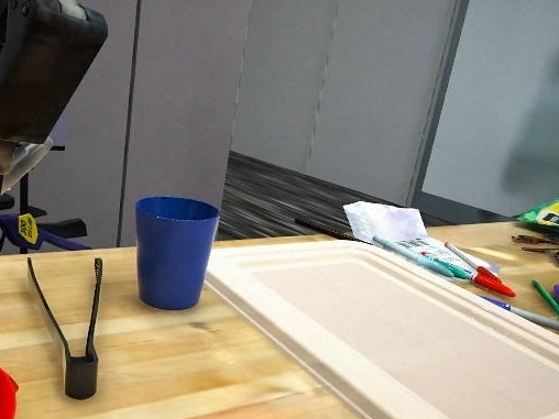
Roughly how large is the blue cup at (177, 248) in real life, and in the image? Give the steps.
True span: about 11.8 cm
Edges: (177, 196), (177, 310)
Span in pixels = 310 - 196 = 114 px
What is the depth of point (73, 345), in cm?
48.5
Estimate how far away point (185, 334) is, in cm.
52.7
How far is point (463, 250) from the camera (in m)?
0.889
